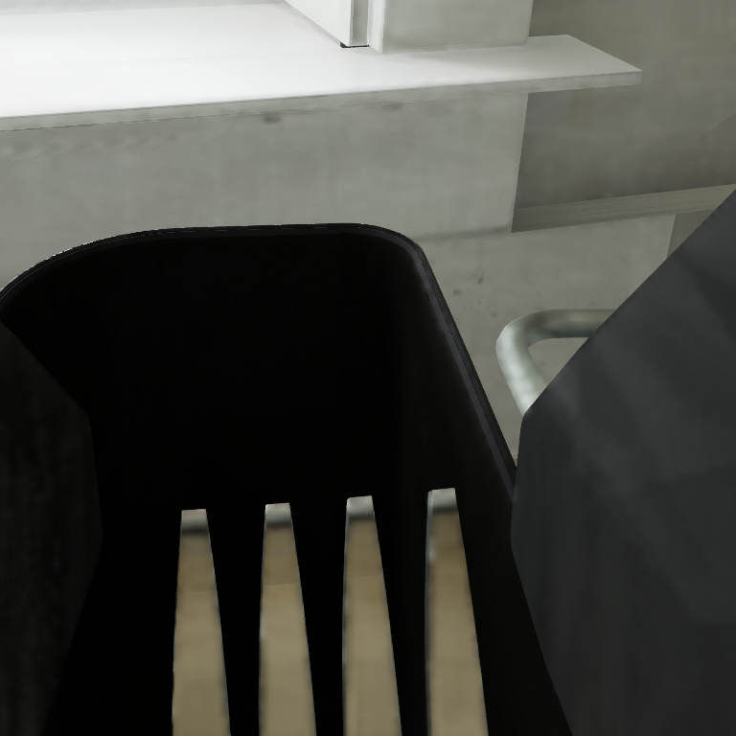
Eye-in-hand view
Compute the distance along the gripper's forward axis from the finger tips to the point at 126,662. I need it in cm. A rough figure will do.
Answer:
~7 cm
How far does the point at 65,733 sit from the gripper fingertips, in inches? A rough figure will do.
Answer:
~4 in
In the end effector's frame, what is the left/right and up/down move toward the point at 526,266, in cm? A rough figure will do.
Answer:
right by 8 cm, down by 9 cm
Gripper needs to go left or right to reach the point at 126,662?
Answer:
left
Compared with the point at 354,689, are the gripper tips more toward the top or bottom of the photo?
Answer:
top
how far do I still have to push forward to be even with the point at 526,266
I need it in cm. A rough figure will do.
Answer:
~29 cm
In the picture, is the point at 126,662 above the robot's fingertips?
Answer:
no
